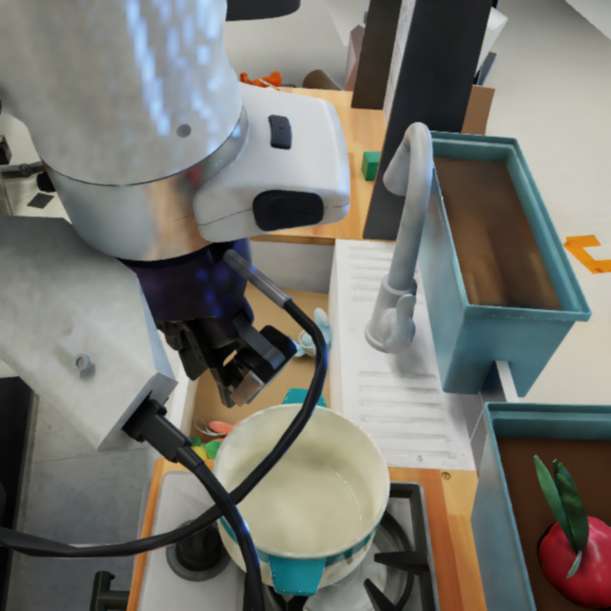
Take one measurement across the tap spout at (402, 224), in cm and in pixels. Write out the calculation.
True size ≈ 15.5 cm
Edge pixels: (396, 290), (413, 123)
Size in pixels = sqrt((413 - 396)^2 + (290 - 123)^2) = 168 px
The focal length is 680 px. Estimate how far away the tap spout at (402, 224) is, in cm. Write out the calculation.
Depth = focal length * true size / size in pixels = 680 * 15.5 / 168 = 62.7 cm
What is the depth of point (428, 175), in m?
0.582
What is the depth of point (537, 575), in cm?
38.3
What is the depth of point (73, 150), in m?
0.252
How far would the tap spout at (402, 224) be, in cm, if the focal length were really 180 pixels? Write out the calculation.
Depth = focal length * true size / size in pixels = 180 * 15.5 / 168 = 16.6 cm
